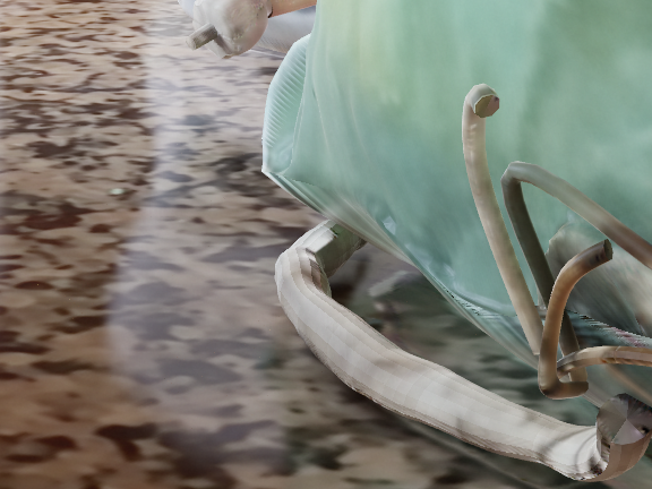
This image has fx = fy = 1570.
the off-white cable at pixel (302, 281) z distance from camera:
14.3in
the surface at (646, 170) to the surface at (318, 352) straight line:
4.6in
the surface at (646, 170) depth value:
9.7in
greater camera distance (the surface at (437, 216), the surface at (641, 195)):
the surface at (437, 216)
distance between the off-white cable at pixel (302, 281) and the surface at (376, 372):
1.8in
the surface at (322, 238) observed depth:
15.5in
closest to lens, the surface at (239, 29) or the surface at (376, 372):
the surface at (376, 372)
